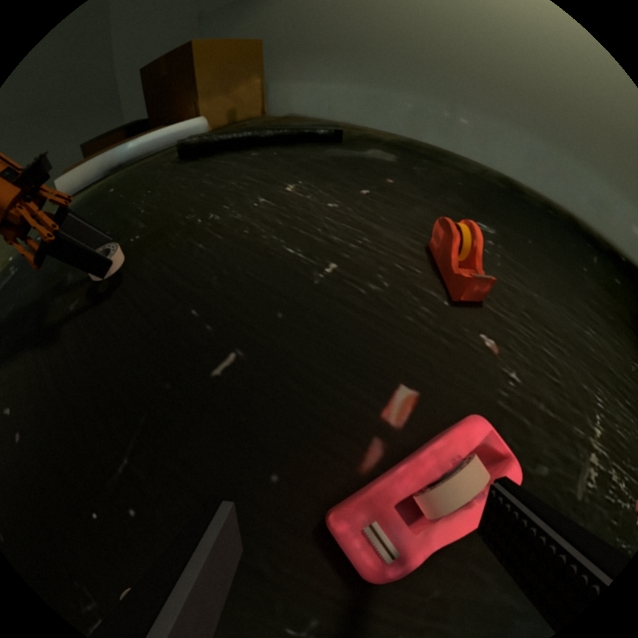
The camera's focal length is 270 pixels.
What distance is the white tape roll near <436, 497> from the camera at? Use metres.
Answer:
Around 0.100 meters.
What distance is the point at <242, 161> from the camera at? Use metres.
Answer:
Around 0.461 meters.
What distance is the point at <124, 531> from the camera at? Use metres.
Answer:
Around 0.102 meters.
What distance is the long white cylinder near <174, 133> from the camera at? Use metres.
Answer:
Around 0.583 meters.
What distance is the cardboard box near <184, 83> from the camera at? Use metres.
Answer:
Around 0.577 meters.
